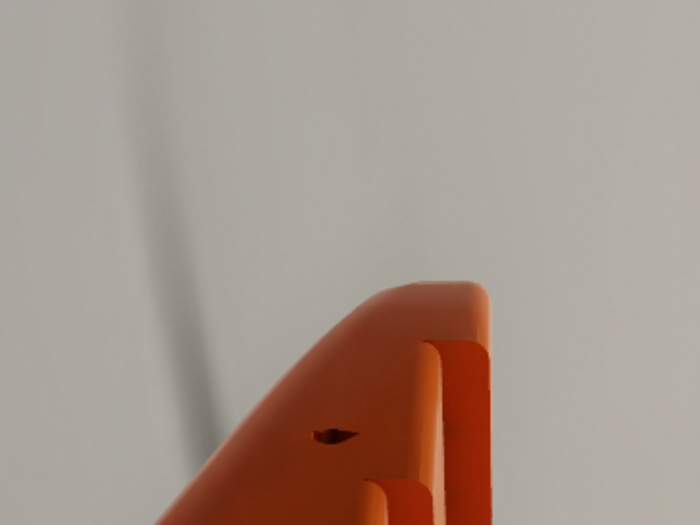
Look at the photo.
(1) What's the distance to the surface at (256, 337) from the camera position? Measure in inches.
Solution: The camera is 6.8 in from the surface at (256, 337).
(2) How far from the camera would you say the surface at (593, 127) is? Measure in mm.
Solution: Looks like 204 mm.
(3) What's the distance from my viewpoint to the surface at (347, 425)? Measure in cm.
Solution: It's roughly 8.1 cm from the lens.
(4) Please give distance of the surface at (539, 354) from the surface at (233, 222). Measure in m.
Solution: 0.050 m or so.
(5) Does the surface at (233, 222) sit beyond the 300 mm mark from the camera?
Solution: no
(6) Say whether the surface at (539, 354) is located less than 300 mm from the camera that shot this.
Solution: yes
